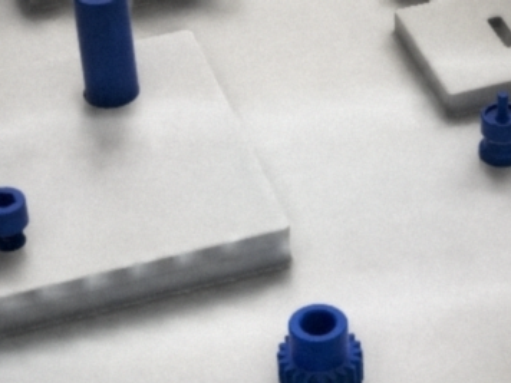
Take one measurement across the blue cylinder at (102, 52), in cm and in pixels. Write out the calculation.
Physical size ≈ 1.6 cm
Edge pixels: (80, 55), (134, 49)
Size in pixels = √((134 - 80)² + (55 - 49)²) = 54 px
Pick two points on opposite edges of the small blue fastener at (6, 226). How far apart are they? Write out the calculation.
Physical size ≈ 1.8 cm
Edge pixels: (0, 188), (11, 251)
Size in pixels = √((11 - 0)² + (251 - 188)²) = 64 px
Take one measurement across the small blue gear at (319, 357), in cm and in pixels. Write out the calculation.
Physical size ≈ 2.2 cm
Edge pixels: (277, 357), (362, 357)
Size in pixels = 362 - 277 = 85 px
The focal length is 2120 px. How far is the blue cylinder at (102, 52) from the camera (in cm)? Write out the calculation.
Distance = focal length × physical size / size in pixels = 2120 × 1.6 / 54 = 62.8 cm
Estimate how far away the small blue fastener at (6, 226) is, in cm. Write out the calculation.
Distance = focal length × physical size / size in pixels = 2120 × 1.8 / 64 = 59.6 cm
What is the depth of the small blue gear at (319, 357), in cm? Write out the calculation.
Distance = focal length × physical size / size in pixels = 2120 × 2.2 / 85 = 54.9 cm
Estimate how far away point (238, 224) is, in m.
0.58
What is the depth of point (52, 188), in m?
0.60
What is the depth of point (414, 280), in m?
0.58
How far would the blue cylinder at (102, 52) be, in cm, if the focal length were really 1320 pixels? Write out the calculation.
Distance = focal length × physical size / size in pixels = 1320 × 1.6 / 54 = 39.1 cm
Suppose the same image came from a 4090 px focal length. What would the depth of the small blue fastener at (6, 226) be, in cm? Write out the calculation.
Distance = focal length × physical size / size in pixels = 4090 × 1.8 / 64 = 115.0 cm
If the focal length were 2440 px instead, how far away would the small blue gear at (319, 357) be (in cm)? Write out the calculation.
Distance = focal length × physical size / size in pixels = 2440 × 2.2 / 85 = 63.2 cm
